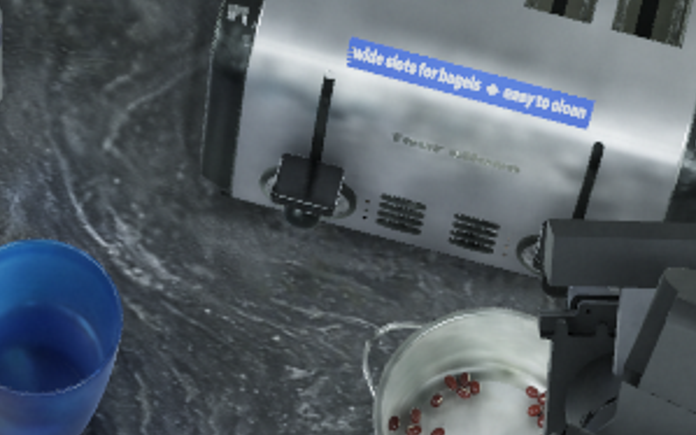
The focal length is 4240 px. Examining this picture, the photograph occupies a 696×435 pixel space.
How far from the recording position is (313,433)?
7.325 feet

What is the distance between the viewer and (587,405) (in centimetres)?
202.4

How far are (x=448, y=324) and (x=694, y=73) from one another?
0.598 ft

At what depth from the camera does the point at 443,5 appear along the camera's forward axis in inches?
83.85

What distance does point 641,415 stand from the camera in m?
1.943

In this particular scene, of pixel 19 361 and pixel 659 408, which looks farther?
pixel 19 361

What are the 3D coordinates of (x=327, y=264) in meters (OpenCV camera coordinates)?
(-0.011, 0.025, 2.273)

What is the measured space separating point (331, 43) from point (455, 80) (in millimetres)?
64

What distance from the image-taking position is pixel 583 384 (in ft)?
6.713

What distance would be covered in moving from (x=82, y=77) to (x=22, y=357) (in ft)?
0.555

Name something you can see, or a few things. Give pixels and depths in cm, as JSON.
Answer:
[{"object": "blue cup", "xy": [36, 366], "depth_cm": 223.1}]

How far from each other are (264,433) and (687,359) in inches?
14.20

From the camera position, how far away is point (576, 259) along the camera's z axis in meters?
2.009

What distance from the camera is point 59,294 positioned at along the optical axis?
7.162ft

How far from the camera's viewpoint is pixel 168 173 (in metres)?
2.287

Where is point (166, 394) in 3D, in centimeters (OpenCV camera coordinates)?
(-9.6, 9.3, 223.6)
